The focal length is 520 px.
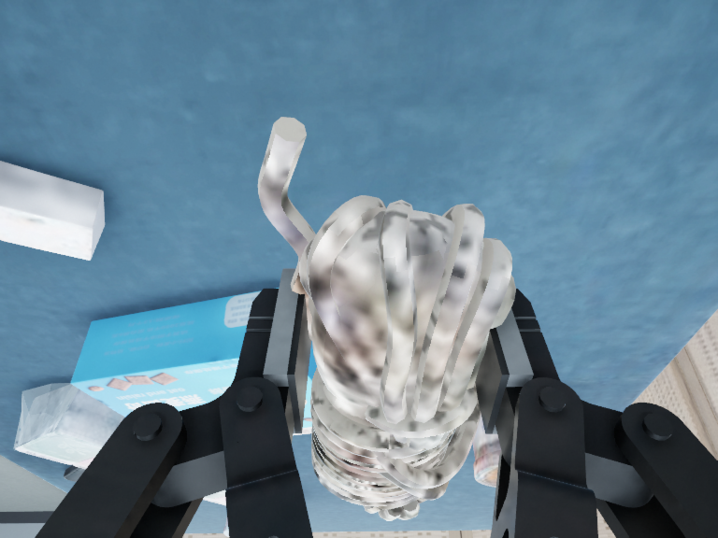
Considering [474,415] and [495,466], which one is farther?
[495,466]

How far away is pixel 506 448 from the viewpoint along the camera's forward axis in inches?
4.39

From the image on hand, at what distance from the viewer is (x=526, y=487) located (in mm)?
84

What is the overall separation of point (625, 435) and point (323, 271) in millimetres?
65

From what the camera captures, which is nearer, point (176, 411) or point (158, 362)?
point (176, 411)

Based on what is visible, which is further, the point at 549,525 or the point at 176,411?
the point at 176,411

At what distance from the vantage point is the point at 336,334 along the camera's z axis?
0.116 m

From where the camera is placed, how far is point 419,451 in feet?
0.483

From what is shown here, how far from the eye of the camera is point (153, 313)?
377mm

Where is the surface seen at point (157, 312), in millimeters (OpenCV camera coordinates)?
(-146, 31, 377)

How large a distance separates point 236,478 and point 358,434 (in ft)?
0.189

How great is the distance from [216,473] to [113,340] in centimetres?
30.6

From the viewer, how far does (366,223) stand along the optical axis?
10.4 cm

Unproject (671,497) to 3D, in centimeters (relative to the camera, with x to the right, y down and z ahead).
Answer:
(5.3, 3.9, 8.8)

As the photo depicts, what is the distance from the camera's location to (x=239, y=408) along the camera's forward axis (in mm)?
101

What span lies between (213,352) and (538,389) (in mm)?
270

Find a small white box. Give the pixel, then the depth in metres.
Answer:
[48, 214], 0.264 metres

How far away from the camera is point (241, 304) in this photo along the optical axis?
14.11 inches
